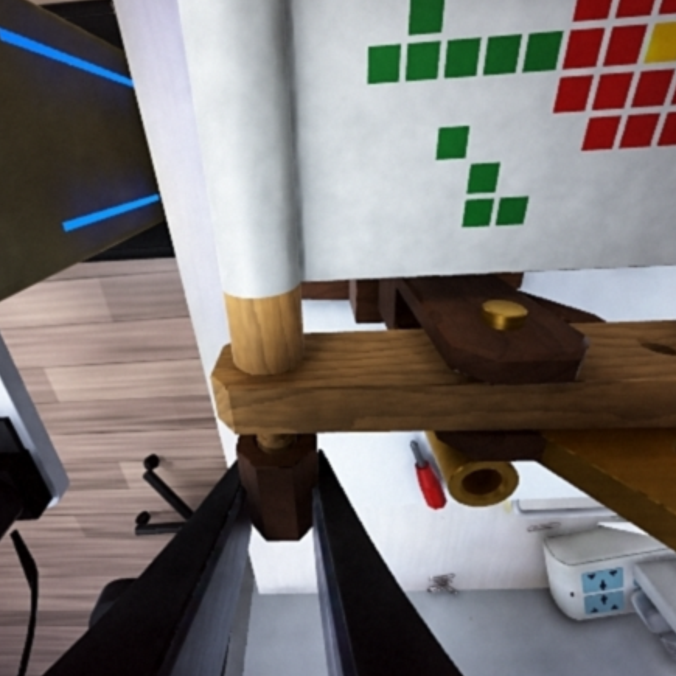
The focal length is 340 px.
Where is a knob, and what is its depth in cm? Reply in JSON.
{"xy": [286, 479], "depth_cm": 7.8}
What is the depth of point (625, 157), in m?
0.06
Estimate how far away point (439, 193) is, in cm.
6.0
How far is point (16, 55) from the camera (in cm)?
42.2
